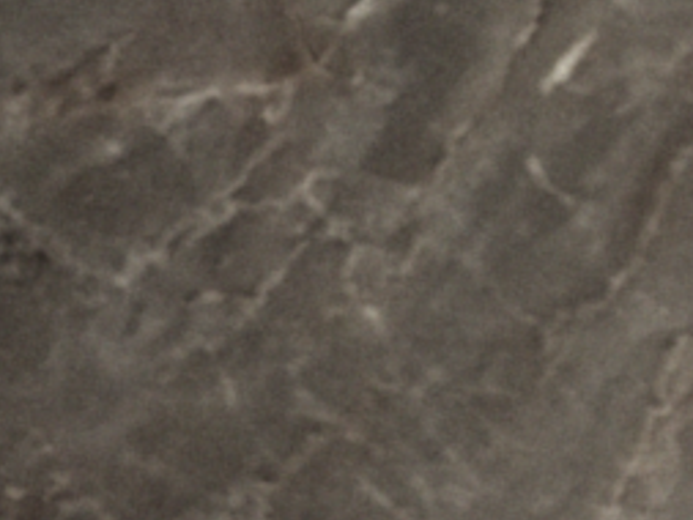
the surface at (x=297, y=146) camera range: 22.4 cm
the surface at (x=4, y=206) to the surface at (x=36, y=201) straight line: 0.5 cm
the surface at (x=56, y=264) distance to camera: 23.3 cm
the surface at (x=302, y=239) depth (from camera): 22.7 cm
